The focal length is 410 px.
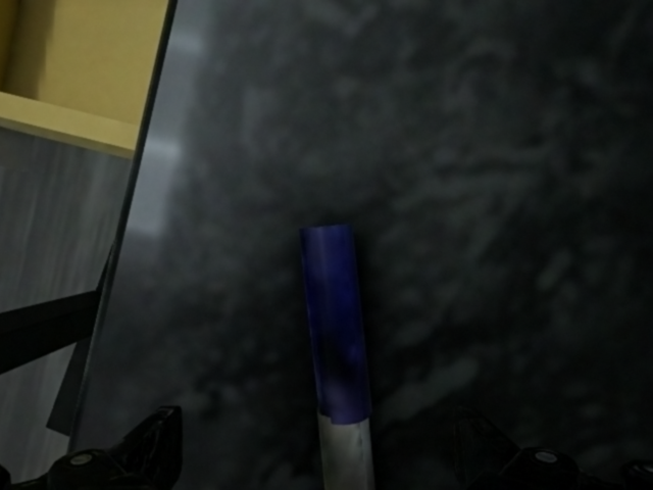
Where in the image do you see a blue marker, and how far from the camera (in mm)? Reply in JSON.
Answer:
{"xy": [348, 388], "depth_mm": 129}

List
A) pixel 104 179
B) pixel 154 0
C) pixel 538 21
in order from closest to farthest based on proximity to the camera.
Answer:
pixel 538 21, pixel 154 0, pixel 104 179

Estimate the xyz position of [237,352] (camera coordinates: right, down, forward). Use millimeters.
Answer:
(-32, 39, 148)

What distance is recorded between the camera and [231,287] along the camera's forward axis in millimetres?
147

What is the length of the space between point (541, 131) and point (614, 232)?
4.3 centimetres

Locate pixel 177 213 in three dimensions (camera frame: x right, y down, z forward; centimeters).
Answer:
(-5.3, -1.1, 14.7)

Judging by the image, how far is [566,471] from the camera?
8.4cm

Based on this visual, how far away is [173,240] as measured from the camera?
147mm

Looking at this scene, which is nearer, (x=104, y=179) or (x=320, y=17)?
(x=320, y=17)

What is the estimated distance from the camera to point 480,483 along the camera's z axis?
7.1cm

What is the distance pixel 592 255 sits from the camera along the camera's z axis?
0.475 feet

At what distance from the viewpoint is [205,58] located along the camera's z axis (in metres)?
0.145

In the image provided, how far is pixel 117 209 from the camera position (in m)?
1.028

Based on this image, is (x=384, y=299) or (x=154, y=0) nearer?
(x=384, y=299)

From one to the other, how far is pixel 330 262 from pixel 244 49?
0.081 m

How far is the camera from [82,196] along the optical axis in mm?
1028

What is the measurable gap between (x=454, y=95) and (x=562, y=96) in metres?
0.037

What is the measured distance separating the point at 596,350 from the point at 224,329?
0.430ft
